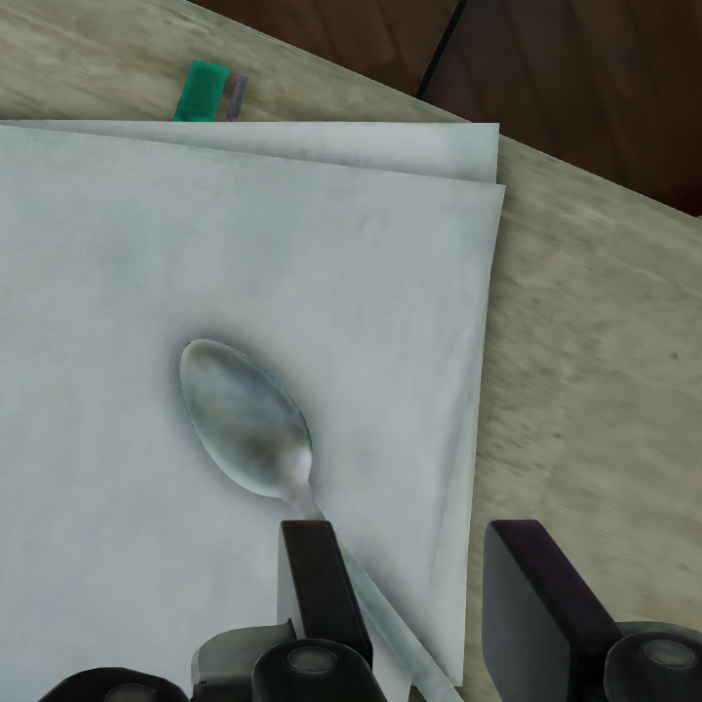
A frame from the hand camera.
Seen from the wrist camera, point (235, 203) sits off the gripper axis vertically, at 2.6 cm up.
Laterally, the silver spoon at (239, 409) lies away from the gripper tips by 1.2 cm to the left.
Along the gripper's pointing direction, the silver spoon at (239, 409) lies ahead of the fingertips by 16.9 cm.
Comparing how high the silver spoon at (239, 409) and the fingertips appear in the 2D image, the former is higher.
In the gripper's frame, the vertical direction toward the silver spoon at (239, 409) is down.
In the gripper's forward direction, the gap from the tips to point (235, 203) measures 16.9 cm.
